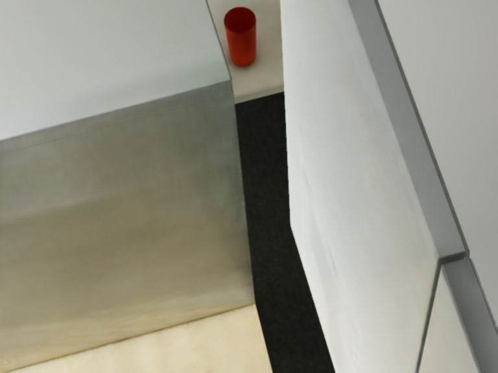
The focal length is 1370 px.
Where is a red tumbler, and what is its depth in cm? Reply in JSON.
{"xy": [245, 29], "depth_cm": 246.5}
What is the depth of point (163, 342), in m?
2.077
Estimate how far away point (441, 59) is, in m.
0.863
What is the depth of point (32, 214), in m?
1.634
